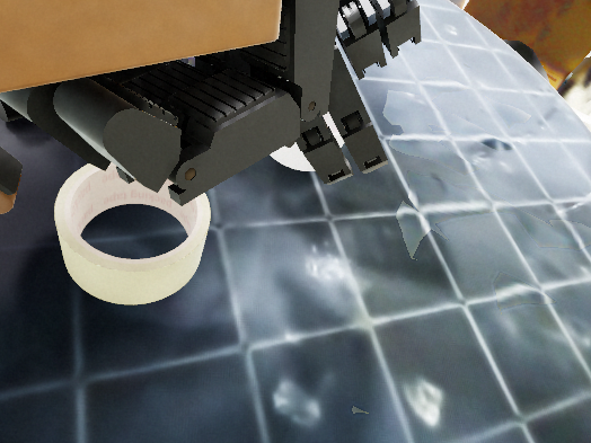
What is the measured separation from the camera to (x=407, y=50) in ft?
2.03

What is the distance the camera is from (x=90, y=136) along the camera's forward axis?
4.13 inches

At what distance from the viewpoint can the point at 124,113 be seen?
0.333 feet

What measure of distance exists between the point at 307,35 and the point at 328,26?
0.01m

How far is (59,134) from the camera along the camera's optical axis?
12.1 cm

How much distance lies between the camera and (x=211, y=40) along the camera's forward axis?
0.319 ft

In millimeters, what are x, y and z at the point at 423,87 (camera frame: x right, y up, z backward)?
(170, 178, -572)

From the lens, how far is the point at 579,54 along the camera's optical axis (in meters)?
1.20

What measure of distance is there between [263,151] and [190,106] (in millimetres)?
27

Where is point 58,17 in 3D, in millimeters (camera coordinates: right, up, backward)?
(-38, 33, -72)

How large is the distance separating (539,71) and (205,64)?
827 millimetres

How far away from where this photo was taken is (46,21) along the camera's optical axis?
71mm

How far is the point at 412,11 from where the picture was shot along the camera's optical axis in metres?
0.29

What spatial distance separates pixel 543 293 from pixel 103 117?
1.455 ft

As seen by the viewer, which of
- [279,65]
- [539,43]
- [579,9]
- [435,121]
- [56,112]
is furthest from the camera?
[539,43]

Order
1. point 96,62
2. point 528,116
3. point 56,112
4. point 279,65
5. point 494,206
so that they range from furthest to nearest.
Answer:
point 528,116
point 494,206
point 279,65
point 56,112
point 96,62

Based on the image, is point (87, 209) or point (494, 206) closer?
point (87, 209)

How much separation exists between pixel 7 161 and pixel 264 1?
173 millimetres

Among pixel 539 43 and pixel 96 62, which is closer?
pixel 96 62

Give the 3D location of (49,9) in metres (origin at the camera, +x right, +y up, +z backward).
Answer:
(-0.038, 0.033, -0.070)

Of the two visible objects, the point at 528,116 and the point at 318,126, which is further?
the point at 528,116

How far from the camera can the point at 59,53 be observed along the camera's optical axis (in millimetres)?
74

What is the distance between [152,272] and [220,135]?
16.8 centimetres
